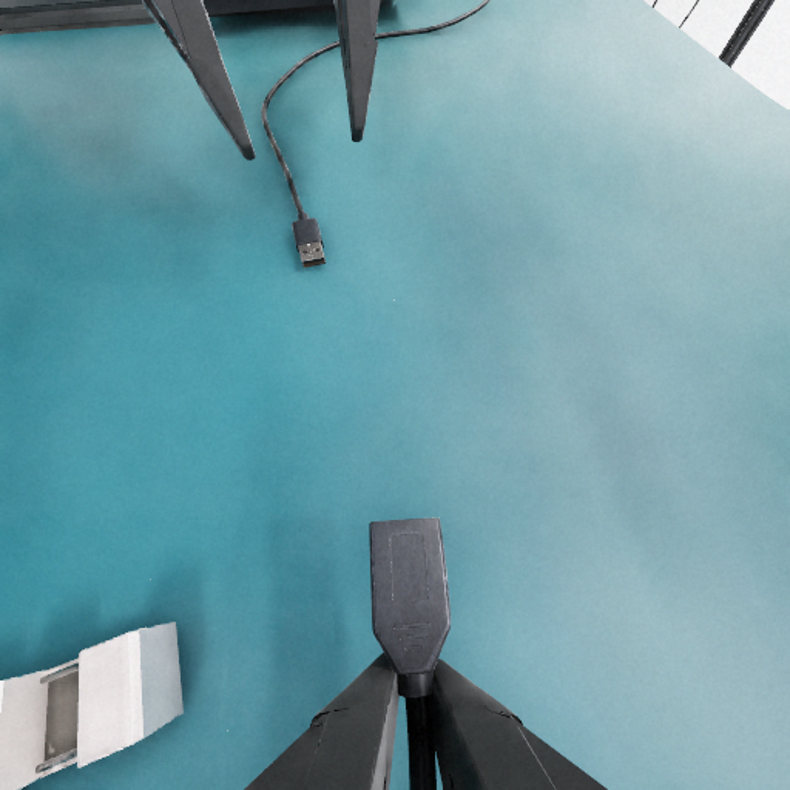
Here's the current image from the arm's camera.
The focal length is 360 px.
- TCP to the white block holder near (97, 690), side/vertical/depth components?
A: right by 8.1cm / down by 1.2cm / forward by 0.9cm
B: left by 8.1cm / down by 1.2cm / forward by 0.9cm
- B: left by 8.1cm / down by 1.2cm / forward by 0.9cm
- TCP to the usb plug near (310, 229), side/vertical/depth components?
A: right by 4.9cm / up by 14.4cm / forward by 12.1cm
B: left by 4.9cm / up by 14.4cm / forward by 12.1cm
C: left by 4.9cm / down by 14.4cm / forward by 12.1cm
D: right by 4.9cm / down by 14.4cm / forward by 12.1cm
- B: left by 4.9cm / up by 14.4cm / forward by 12.1cm
